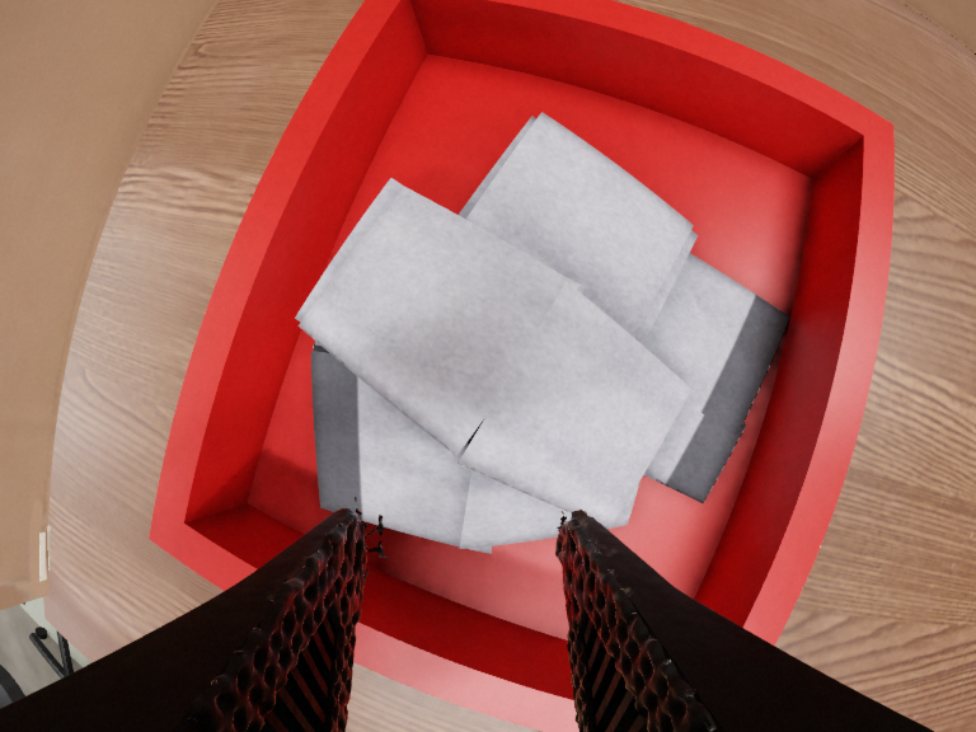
| the folded cloth at (502, 367) alignment move from the gripper axis | Right 0.4 in, then up 0.0 in. |
| the spot at pixel (455, 118) alignment move from the gripper axis | Left 0.5 in, then up 3.9 in. |
| the spot at pixel (59, 46) alignment move from the gripper axis | Left 11.2 in, then up 7.7 in. |
| axial distance tip to the folded cloth at (502, 367) | 3.4 in. |
| fingertip-to-spot at pixel (858, 470) lateral offset | Right 8.9 in. |
| lens-to-spot at pixel (858, 470) distance | 8.7 in. |
| fingertips to the spot at pixel (455, 118) along approach axis | 8.7 in. |
